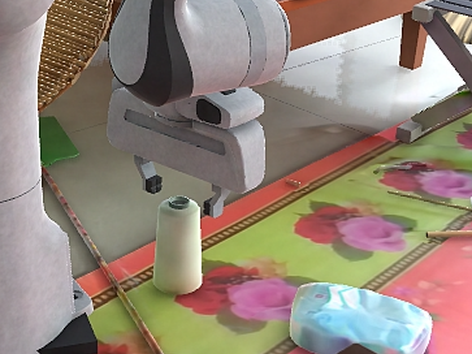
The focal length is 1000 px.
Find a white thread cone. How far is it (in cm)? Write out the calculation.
Location: (172, 249)
Edge pixels: (177, 196), (177, 293)
Apparent size = 293 - 196 = 97 px
True size ~ 11.5 cm
Depth = focal length * true size / apparent size = 1000 * 11.5 / 97 = 118.6 cm
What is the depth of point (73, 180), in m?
1.427
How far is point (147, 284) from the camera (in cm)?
120.4
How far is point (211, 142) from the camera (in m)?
1.083
